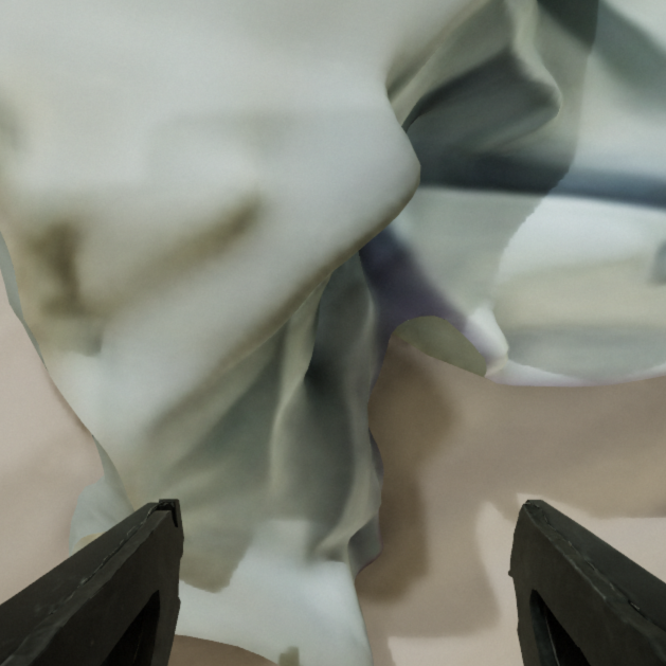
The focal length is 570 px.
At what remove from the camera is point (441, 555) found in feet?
0.638

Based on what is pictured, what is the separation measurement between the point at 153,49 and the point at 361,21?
1.36 inches

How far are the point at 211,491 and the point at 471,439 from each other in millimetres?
101

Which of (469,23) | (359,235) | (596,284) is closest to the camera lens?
(359,235)

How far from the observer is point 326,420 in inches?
5.46

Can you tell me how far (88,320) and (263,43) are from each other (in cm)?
6.1

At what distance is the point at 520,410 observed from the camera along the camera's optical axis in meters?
0.200

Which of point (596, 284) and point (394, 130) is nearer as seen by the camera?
point (394, 130)

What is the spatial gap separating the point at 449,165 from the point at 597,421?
112 mm

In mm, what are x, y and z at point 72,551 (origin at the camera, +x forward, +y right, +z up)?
(171, -78, -66)

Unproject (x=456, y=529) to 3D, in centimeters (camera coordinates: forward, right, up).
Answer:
(19.5, 4.2, -6.7)

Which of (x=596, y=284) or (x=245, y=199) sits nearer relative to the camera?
(x=245, y=199)

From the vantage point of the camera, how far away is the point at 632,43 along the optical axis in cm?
12.3

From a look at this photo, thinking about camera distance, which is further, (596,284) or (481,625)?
(481,625)

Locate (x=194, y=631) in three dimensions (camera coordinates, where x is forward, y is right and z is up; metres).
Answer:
(0.159, -0.039, -0.083)

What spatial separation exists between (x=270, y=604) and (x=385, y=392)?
82 millimetres

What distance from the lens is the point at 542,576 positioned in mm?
79

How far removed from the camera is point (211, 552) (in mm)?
154

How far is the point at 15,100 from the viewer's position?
98 mm

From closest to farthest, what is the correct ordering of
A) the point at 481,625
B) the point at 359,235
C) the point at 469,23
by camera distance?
the point at 359,235 < the point at 469,23 < the point at 481,625

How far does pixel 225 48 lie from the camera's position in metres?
0.093

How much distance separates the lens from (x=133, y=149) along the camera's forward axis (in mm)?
94
